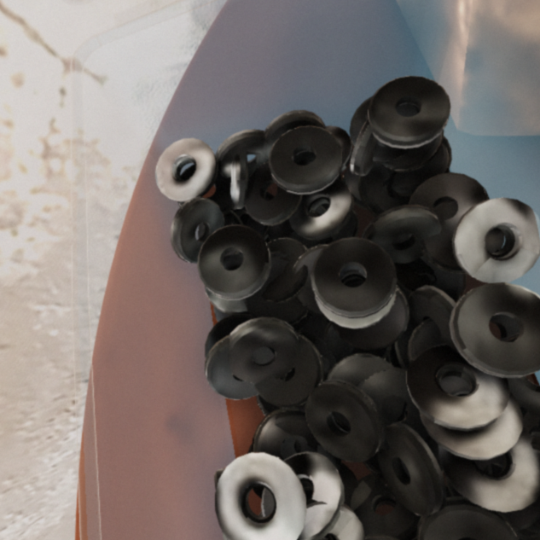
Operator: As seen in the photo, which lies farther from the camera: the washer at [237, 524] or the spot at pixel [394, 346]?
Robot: the spot at pixel [394, 346]
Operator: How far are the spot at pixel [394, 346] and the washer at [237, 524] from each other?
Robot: 4.9 centimeters
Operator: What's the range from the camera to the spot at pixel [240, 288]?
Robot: 8.7 centimeters
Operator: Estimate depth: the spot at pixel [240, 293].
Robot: 8.7 centimeters
